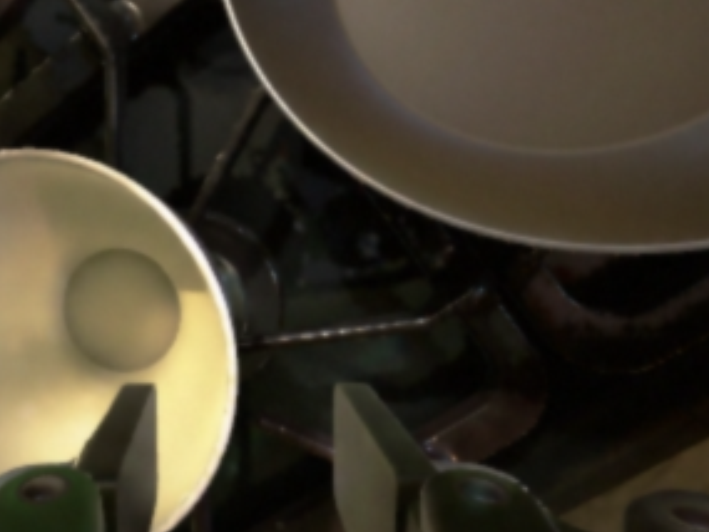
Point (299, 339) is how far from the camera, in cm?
20.7
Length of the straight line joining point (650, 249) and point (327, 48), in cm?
10.5
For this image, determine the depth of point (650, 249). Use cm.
14.5
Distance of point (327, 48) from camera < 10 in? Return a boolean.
True
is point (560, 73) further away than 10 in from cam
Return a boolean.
False
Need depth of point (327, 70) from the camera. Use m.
0.177
